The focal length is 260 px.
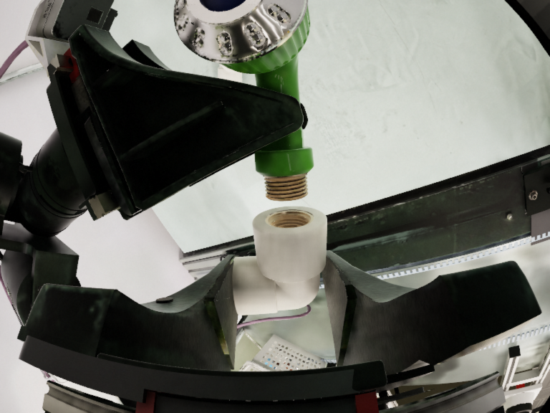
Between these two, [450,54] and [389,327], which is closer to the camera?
[389,327]

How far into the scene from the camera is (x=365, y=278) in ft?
0.298

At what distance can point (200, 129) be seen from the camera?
0.106m

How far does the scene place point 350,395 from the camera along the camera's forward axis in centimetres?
2.5

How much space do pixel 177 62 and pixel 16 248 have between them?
402 mm

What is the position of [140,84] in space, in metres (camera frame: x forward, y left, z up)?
(0.104, 0.064, 0.058)

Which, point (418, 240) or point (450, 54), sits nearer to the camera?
point (450, 54)

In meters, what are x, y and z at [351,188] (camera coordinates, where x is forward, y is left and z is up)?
(0.389, -0.117, 0.027)

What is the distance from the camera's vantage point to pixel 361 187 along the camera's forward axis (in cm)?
38.1

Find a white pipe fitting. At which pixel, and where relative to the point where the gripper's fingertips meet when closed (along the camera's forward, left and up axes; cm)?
(283, 230), offset (-3.0, -0.1, 1.4)

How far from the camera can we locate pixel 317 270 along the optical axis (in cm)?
12.1

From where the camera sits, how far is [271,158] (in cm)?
10.8

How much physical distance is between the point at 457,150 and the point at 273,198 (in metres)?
0.307

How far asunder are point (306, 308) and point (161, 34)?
2.173ft

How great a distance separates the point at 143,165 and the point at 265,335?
0.784 m

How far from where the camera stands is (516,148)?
0.240 m

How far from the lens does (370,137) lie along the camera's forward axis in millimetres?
335

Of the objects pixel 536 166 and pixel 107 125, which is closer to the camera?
pixel 107 125
